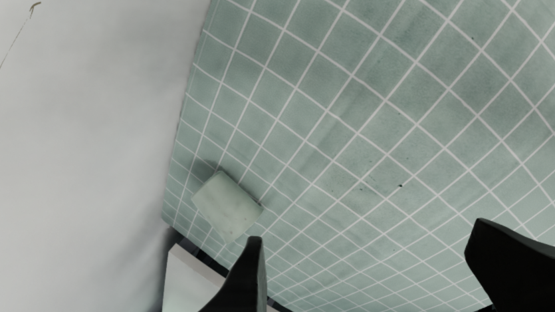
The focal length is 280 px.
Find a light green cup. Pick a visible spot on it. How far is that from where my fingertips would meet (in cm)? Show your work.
Where the fingertips would meet: pixel (377, 239), depth ~ 11.5 cm
Light green cup: pixel (222, 201), depth ~ 36.0 cm
Forward = object depth - fingertip depth = 36.0 - 11.5 = 24.5 cm
Right of the fingertips ~ -10.7 cm
Down from the fingertips ~ 3.2 cm
Straight-line distance = sqrt(forward**2 + right**2 + down**2) = sqrt(24.5**2 + (-10.7)**2 + 3.2**2) = 26.9 cm
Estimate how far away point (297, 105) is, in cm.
29.6
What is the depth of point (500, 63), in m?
0.177
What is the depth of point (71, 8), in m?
0.136
